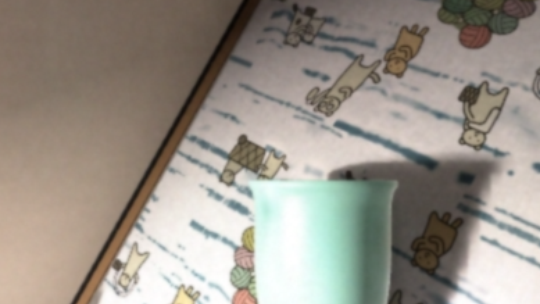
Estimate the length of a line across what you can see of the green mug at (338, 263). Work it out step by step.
Physical size ≈ 7.6 cm
Opposite edges: (254, 263), (390, 264)
Apparent size = √((390 - 254)² + (264 - 263)²) = 136 px
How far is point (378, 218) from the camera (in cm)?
23.0
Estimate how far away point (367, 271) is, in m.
0.226
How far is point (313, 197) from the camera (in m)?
0.216
